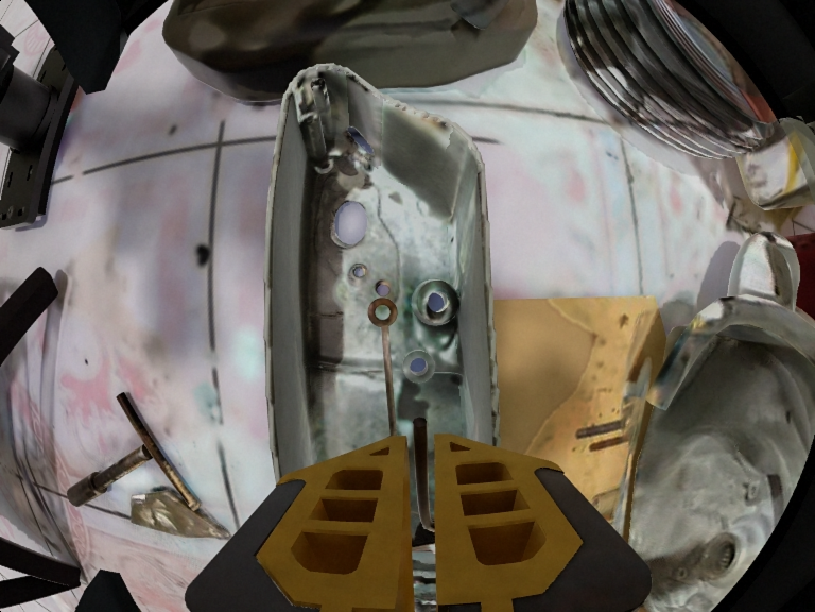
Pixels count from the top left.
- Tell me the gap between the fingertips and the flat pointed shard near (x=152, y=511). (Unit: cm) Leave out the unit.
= 24.9
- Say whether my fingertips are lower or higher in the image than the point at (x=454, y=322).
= lower
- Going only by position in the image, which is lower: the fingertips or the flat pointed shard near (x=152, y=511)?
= the flat pointed shard near (x=152, y=511)
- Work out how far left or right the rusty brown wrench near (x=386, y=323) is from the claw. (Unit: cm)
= 1.6 left
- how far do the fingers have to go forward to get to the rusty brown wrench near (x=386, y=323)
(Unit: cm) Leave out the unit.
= 9.8
